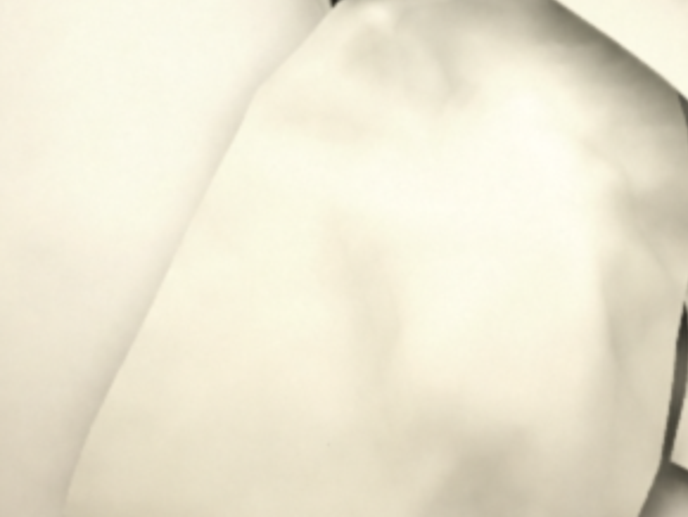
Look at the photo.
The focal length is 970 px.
Along the viewing direction, how far away is the crumpled paper towel seen at (387, 285) in cm? Roughly is fine. Don't use digits.
twenty centimetres

Taking 12 centimetres as the threshold, is pixel (138, 378) beyond it from the camera?
yep

Along the viewing direction, how far away is pixel (288, 174) in cm? Roughly is fine. Don't use digits.
twenty-two centimetres

What's nearer the camera in this picture, pixel (297, 13) or pixel (399, 238)?
pixel (399, 238)

